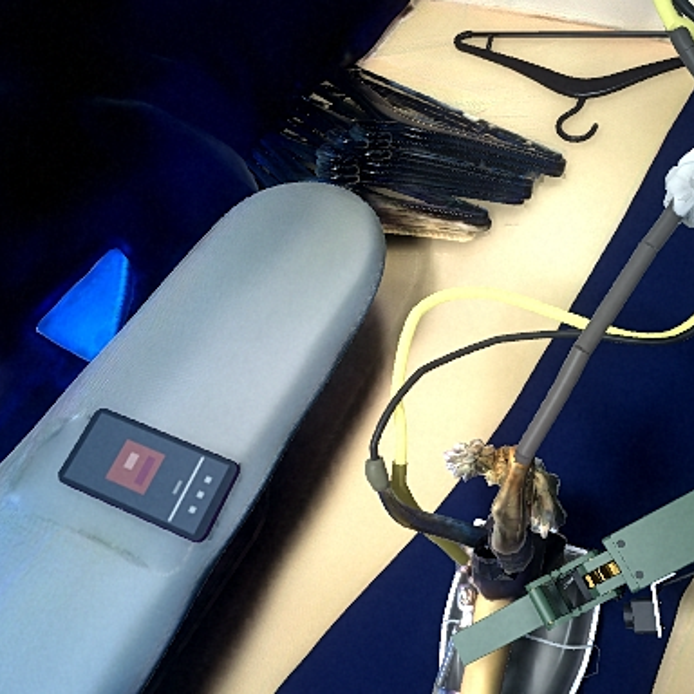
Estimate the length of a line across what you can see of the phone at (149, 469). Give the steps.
Real size ~ 7.5 cm
Edge pixels: (130, 514), (166, 433)
Size in pixels = sqrt((166 - 130)**2 + (514 - 433)**2) = 89 px
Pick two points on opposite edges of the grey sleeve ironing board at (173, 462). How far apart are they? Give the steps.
Real size ~ 23.9 cm
Edge pixels: (65, 390), (263, 522)
Size in pixels = sqrt((263 - 65)**2 + (522 - 390)**2) = 238 px
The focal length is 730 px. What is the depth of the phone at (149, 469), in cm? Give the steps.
Distance from the camera = focal length * real size / size in pixels = 730 * 7.5 / 89 = 61.5 cm
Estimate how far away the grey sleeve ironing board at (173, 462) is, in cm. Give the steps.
Distance from the camera = focal length * real size / size in pixels = 730 * 23.9 / 238 = 73.3 cm
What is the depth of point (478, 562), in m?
0.503
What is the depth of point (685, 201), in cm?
39.0
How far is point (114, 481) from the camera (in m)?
0.642
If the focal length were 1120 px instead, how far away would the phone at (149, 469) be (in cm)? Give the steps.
Distance from the camera = focal length * real size / size in pixels = 1120 * 7.5 / 89 = 94.4 cm
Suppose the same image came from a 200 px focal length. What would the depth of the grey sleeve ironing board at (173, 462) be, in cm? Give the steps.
Distance from the camera = focal length * real size / size in pixels = 200 * 23.9 / 238 = 20.1 cm
